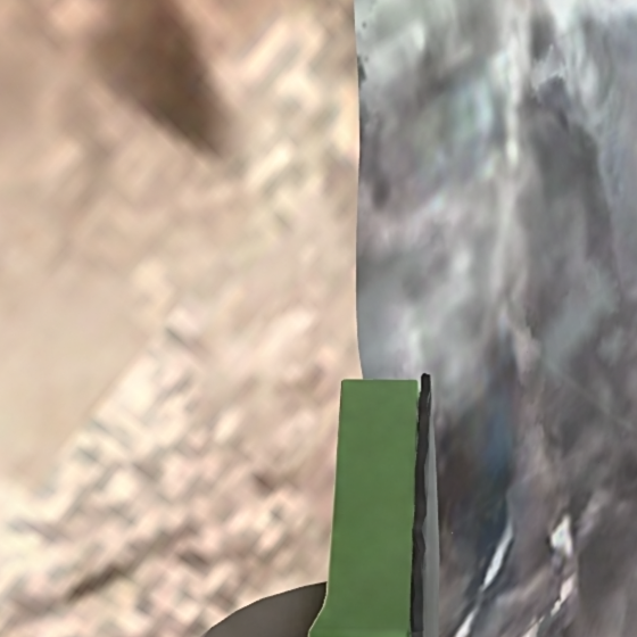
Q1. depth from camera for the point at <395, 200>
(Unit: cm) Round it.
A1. About 18cm from the camera.

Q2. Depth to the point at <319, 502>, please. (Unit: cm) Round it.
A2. Estimated at 24cm.

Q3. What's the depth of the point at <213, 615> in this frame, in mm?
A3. Close to 236mm.

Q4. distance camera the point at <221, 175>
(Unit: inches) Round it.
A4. I'd estimate 8in.

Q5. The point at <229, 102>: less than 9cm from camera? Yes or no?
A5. no

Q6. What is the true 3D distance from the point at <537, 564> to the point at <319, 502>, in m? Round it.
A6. My estimate is 0.04m.

